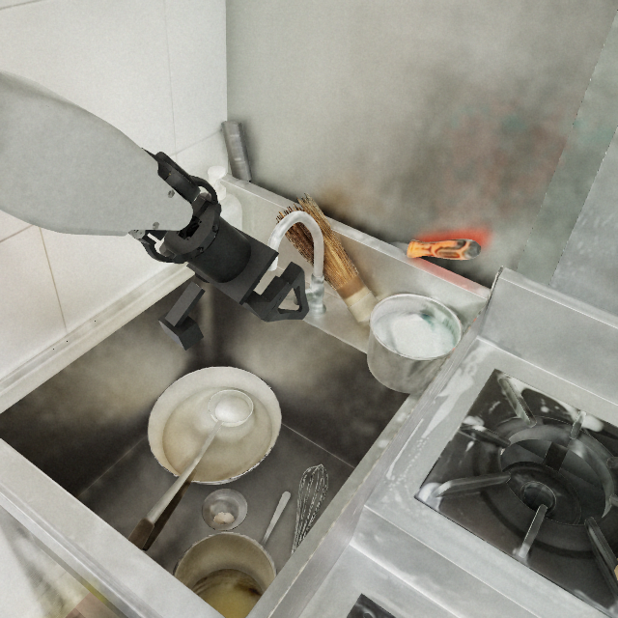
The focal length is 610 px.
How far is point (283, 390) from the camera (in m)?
1.344
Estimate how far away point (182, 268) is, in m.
1.266
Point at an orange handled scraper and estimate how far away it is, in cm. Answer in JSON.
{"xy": [451, 249], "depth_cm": 102.0}
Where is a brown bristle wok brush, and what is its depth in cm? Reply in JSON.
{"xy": [337, 261], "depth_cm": 112.8}
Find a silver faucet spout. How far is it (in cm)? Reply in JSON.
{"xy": [286, 220], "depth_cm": 96.6}
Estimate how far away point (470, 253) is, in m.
0.997
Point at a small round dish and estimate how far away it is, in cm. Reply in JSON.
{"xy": [221, 504], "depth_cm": 128.4}
